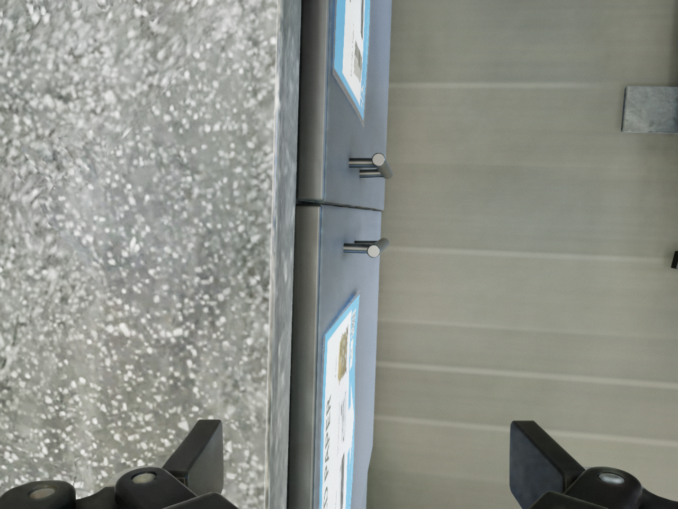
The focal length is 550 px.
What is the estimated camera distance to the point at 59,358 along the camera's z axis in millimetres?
221

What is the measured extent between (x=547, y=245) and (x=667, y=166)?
24.7 cm

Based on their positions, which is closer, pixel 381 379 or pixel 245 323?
pixel 245 323

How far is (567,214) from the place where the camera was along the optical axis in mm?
1006

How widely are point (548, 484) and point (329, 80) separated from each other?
1.033 feet

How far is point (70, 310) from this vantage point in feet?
0.72

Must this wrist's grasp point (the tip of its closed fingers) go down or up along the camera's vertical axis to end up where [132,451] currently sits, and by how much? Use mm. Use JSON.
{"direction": "down", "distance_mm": 21}

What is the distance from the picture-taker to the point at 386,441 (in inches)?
42.85

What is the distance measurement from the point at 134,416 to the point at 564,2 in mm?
1042

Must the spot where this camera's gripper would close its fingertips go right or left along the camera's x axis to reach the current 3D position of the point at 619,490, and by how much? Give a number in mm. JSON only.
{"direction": "right", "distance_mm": 49}

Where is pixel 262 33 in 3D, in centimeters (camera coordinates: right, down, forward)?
(-2.8, -8.1, 20.0)

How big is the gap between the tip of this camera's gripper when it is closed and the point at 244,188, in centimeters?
9.9

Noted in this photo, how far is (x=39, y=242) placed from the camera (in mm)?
219

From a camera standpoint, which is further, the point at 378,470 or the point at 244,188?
the point at 378,470

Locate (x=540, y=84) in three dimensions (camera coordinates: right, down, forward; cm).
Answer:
(36.8, -31.1, 99.7)

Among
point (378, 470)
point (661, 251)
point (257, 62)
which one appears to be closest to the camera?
point (257, 62)

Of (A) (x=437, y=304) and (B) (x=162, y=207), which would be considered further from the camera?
(A) (x=437, y=304)

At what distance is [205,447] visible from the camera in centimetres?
14.3

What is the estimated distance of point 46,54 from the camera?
0.699 feet

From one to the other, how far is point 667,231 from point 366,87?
678 mm

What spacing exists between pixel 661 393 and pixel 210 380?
3.409 ft

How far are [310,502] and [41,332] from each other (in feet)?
0.84

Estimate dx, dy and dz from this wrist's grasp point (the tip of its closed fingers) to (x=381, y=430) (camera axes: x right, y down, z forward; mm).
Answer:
(76, 293, 914)

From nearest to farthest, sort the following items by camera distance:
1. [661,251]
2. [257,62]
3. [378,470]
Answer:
[257,62]
[661,251]
[378,470]

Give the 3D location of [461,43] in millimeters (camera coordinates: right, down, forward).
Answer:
(228, -391, 1013)

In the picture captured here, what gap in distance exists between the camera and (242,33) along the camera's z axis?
0.20 meters

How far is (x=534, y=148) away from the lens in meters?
1.01
